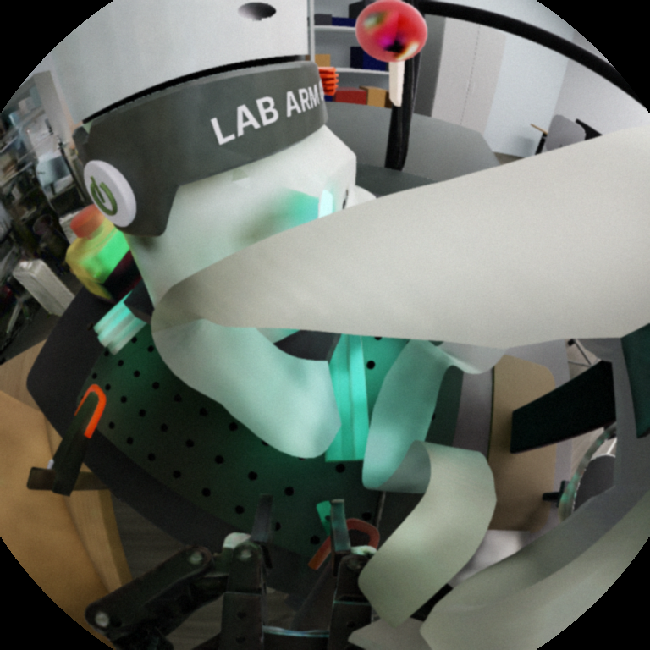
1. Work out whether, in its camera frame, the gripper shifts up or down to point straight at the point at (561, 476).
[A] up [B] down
B
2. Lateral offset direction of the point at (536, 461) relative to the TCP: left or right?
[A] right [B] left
A
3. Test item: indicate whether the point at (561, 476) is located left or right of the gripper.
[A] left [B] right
B
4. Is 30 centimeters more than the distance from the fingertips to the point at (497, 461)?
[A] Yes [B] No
A
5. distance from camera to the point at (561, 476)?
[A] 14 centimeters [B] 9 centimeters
A
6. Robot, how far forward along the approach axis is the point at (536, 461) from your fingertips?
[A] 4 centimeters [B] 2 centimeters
A
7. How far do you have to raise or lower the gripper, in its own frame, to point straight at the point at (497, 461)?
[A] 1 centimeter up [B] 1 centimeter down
B
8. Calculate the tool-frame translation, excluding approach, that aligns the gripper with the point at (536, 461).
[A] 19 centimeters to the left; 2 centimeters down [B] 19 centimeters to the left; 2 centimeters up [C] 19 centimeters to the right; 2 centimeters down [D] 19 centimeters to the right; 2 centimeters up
C
